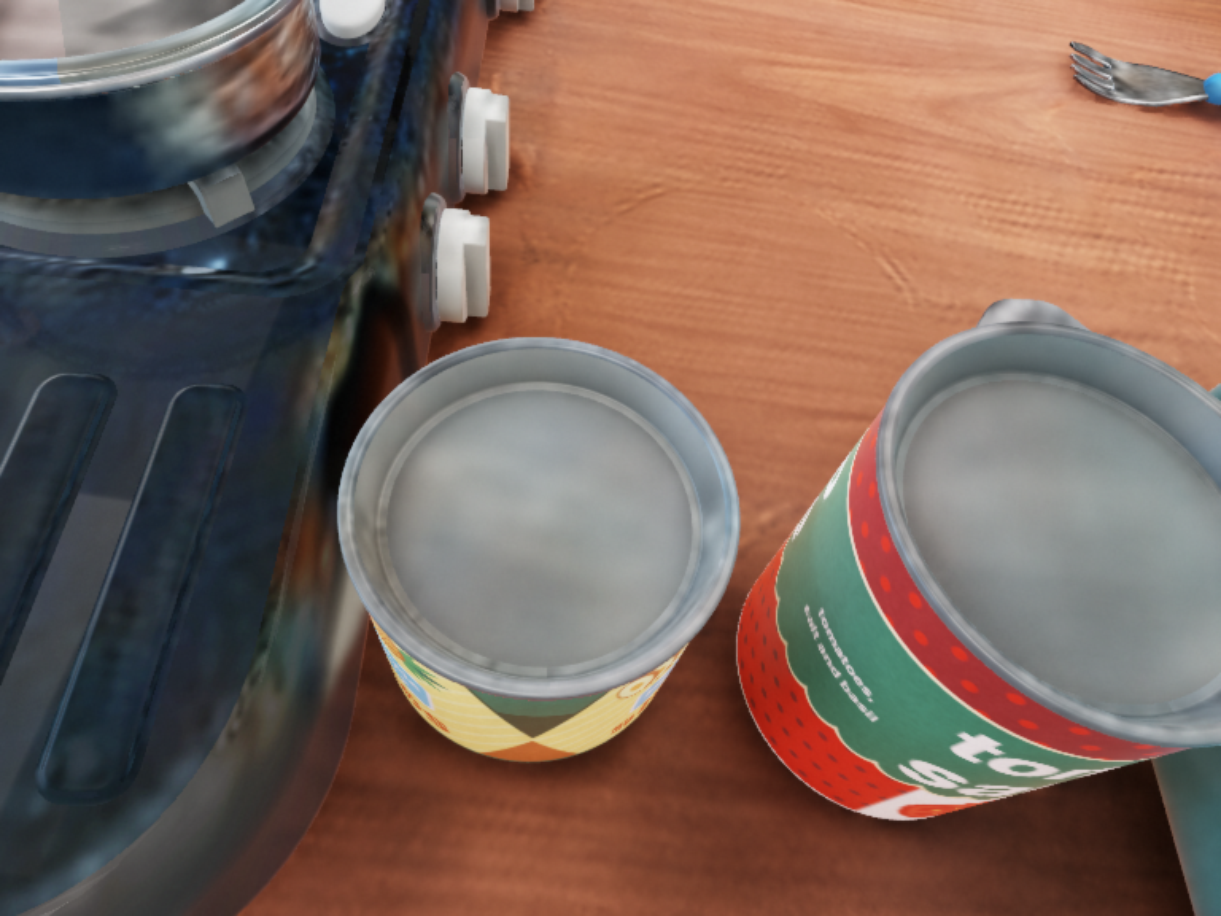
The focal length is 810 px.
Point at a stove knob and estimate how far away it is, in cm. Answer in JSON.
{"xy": [452, 271], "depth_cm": 19.5}
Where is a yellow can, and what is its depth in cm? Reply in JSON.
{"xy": [531, 614], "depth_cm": 13.1}
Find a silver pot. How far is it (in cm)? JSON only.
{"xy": [239, 89], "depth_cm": 15.5}
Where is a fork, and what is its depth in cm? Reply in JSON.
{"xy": [1159, 88], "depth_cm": 31.2}
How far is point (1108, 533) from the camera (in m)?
0.121
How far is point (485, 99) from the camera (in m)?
0.221
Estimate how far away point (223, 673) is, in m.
0.127
